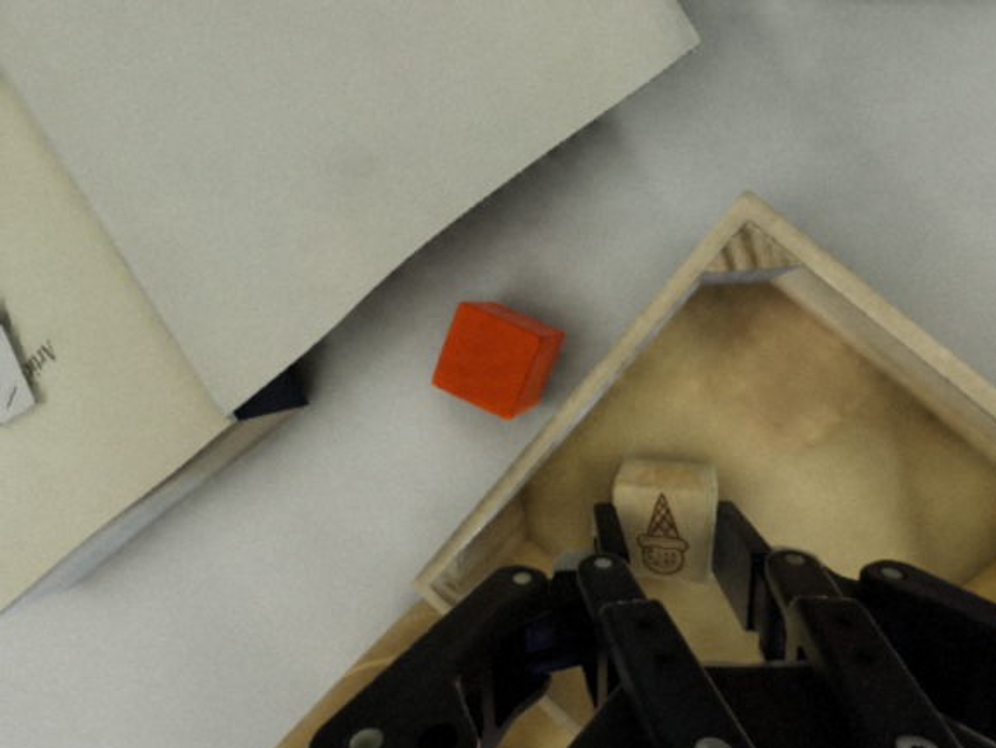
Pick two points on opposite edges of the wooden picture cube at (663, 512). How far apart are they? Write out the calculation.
True size ~ 3.8 cm
Opposite edges: (658, 578), (668, 461)
Apparent size = sqrt((668 - 658)**2 + (578 - 461)**2) = 117 px
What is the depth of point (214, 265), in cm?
17.0
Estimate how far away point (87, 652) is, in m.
0.282
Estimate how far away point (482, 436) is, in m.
0.204
